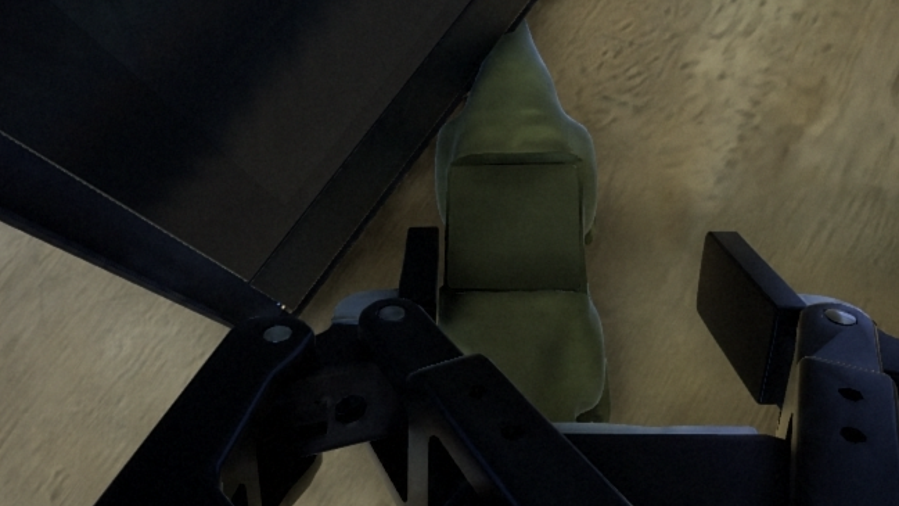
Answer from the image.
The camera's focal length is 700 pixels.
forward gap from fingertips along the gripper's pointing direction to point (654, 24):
8.6 cm
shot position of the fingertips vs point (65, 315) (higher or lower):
higher
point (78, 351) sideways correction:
left by 14.4 cm
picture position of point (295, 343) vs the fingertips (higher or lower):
lower
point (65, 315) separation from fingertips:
16.2 cm
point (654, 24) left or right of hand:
right
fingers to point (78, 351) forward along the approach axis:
3.5 cm
